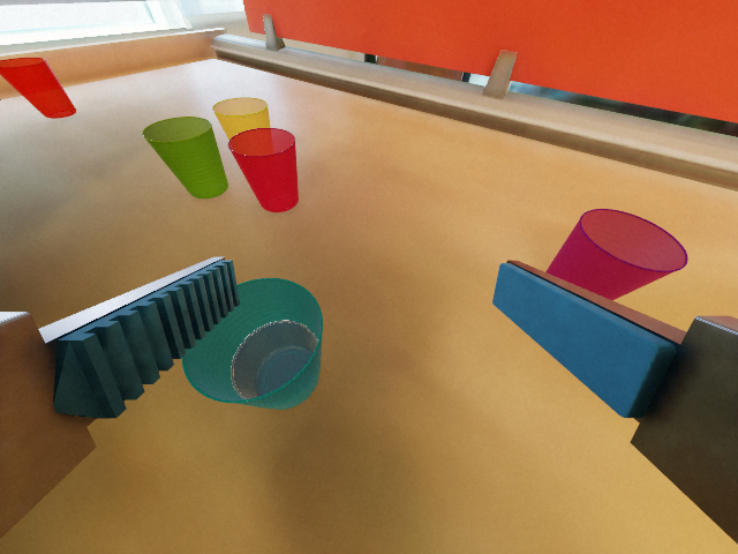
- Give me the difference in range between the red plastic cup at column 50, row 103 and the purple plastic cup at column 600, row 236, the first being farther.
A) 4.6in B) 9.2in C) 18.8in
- B)
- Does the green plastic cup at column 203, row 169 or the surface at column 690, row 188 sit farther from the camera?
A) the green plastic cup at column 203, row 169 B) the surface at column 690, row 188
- B)
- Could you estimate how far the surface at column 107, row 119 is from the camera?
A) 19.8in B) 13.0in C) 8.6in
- A)
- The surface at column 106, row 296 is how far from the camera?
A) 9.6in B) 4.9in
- A)
